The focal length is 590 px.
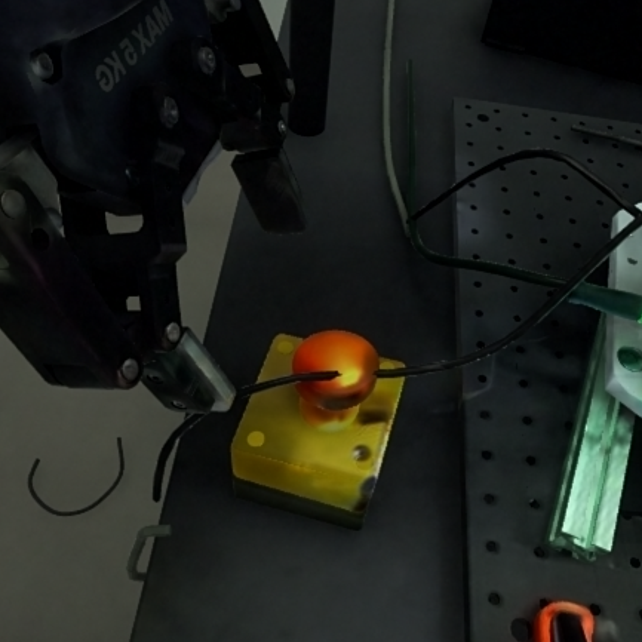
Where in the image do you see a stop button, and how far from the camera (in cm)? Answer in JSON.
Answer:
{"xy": [294, 426], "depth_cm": 27.7}

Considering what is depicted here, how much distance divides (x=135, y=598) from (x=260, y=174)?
0.977m

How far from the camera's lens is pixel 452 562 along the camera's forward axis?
29.2cm

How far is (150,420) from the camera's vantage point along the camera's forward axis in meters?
1.206

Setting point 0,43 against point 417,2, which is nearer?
point 0,43

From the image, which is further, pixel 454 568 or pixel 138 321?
pixel 454 568

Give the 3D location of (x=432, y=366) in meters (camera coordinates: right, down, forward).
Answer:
(0.051, 0.021, 0.263)

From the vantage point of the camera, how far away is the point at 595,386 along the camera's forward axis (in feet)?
1.063

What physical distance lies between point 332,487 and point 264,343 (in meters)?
0.125

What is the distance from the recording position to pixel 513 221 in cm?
43.6

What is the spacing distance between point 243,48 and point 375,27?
1.462 ft

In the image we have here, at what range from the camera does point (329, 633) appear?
26.9 cm

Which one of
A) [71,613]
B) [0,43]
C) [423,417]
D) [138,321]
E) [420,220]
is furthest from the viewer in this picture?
[71,613]

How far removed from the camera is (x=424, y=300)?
0.399 meters

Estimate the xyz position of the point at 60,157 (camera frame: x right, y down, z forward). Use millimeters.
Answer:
(-59, -36, 140)

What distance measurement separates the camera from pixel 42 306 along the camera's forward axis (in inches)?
5.30

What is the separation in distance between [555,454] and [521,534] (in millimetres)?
54

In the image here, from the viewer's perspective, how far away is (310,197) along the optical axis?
45.3 centimetres
